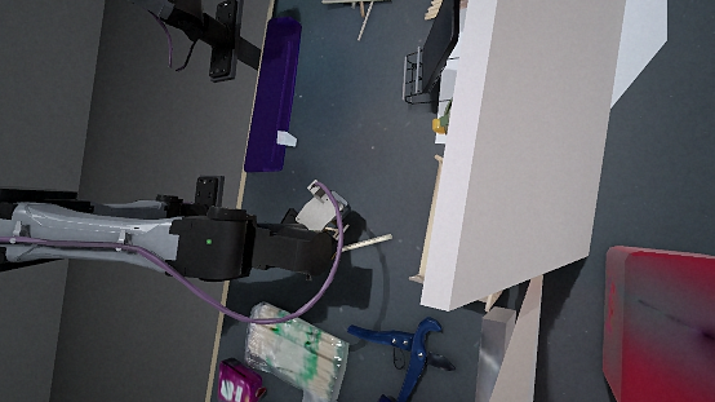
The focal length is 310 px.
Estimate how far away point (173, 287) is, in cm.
202.2
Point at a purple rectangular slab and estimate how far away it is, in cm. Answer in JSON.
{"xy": [278, 63], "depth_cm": 72.7}
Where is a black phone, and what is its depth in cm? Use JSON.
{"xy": [444, 38], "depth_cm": 37.9}
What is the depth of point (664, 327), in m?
0.297
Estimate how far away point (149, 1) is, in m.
0.644
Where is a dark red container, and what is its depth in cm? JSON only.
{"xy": [687, 358], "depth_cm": 28.7}
